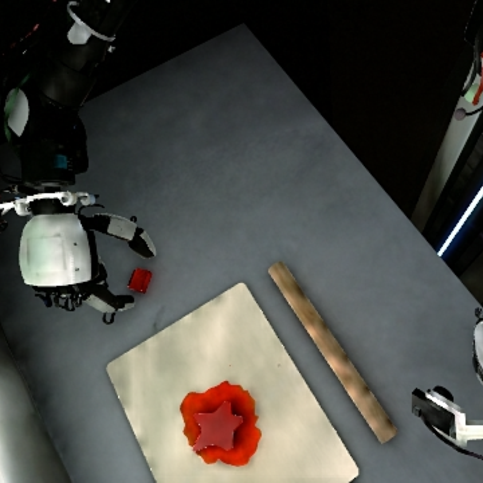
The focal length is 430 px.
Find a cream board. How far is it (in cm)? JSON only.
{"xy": [158, 362], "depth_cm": 60.5}
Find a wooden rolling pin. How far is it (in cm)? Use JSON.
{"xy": [383, 425], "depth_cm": 54.7}
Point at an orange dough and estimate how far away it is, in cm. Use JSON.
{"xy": [244, 431], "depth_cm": 56.4}
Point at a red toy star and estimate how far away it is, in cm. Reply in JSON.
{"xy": [219, 435], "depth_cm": 55.5}
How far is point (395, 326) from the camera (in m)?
0.62
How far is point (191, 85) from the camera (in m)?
0.80
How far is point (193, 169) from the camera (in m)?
0.73
